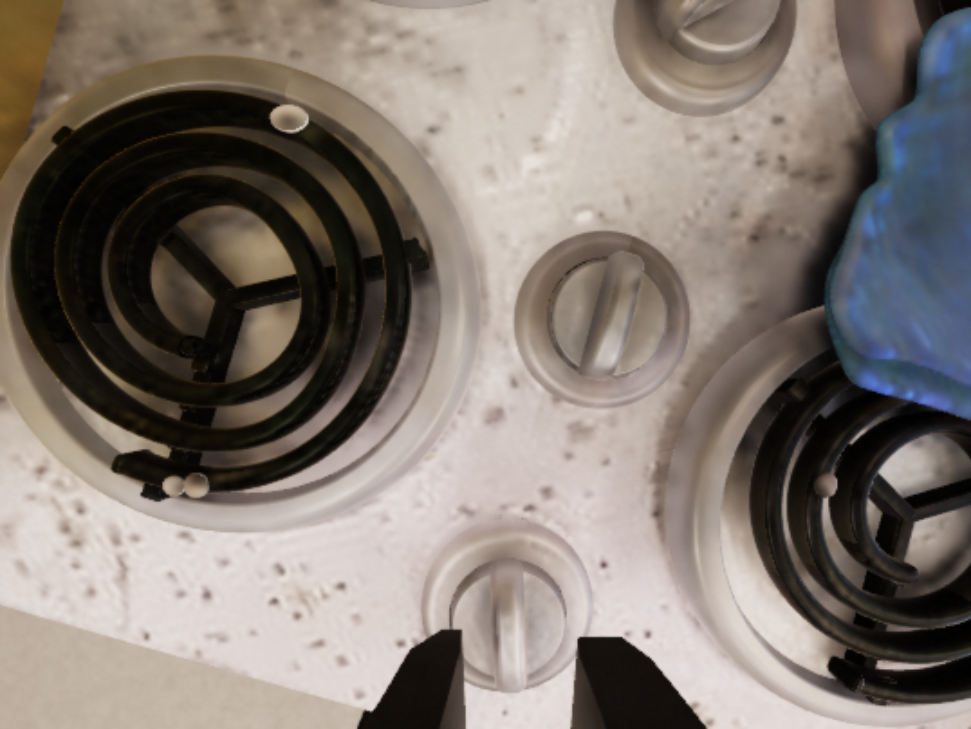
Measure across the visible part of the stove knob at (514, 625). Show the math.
True size ≈ 3.5 cm
Edges: (464, 577), (551, 660)
Size in the image = √((551 - 464)² + (660 - 577)²) = 120 px
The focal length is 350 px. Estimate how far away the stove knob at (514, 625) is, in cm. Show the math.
Distance = focal length × true size / size in the image = 350 × 3.5 / 120 = 10.2 cm
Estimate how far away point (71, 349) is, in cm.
9.0
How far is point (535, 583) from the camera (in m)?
0.101
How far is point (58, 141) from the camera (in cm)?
8.7
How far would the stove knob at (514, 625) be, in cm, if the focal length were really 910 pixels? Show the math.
Distance = focal length × true size / size in the image = 910 × 3.5 / 120 = 26.5 cm
